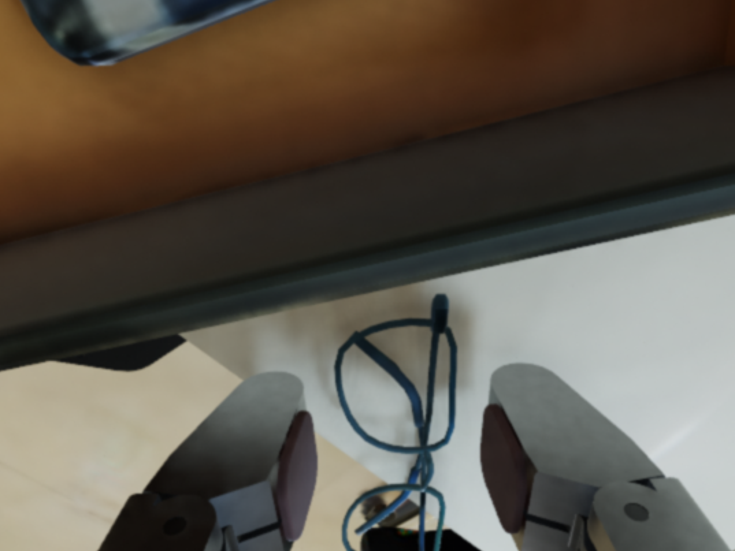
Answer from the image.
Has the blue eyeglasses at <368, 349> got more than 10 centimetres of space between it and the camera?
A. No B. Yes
B. Yes
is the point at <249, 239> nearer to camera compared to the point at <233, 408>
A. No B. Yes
B. Yes
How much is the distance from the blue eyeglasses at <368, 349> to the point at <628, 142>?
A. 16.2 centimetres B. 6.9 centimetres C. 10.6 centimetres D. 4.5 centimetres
C. 10.6 centimetres
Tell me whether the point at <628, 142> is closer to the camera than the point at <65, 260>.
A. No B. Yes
B. Yes
